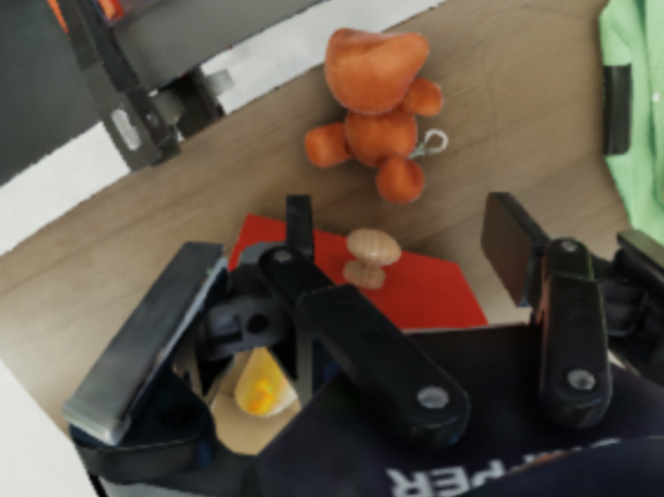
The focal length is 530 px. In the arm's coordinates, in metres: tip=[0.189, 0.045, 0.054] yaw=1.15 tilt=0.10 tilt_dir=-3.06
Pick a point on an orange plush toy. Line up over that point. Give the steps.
Orange plush toy: pixel (385, 94)
Going straight down, the gripper lands at: (378, 164)
Error right in the picture ≈ 0.001 m
Error up in the picture ≈ 0.033 m
Picture right, in the arm's axes = (cos(yaw), sin(yaw)) = (cos(1.15), sin(1.15)) = (0.408, 0.913)
Picture up, in the arm's axes = (-sin(yaw), cos(yaw)) = (-0.913, 0.408)
Move = error right × picture right + error up × picture up = 0.001 × (0.408, 0.913) + 0.033 × (-0.913, 0.408) = (-0.030, 0.014) m
Target = tip + move = (0.189, 0.045) + (-0.030, 0.014) = (0.159, 0.059) m
Length of the move = √((-0.030)² + 0.014²) = 0.033 m
Lined up before the move (within 0.02 m)? 0.033 ≥ 0.02, so no
